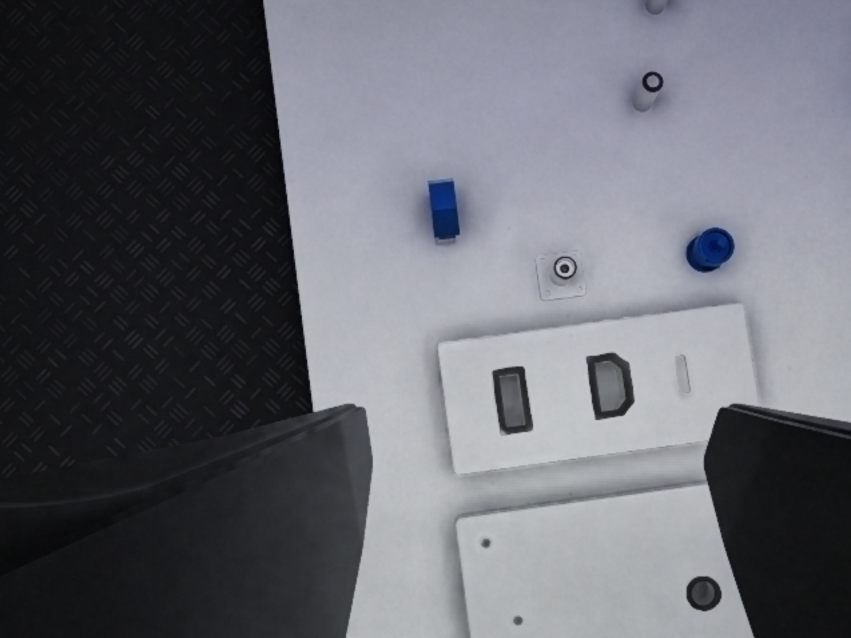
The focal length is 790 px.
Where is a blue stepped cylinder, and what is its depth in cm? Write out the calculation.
Pixel: (707, 253)
Endpoints: (690, 264), (730, 234)
Span in the image = sqrt((730 - 690)**2 + (264 - 234)**2) = 50 px
Actual span ~ 1.9 cm
Distance = focal length * actual span / span in the image = 790 * 1.9 / 50 = 30.0 cm
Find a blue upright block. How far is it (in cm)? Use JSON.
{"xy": [438, 201], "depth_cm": 28.1}
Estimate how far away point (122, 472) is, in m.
0.047
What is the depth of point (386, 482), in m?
0.301
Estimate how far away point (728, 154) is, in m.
0.310
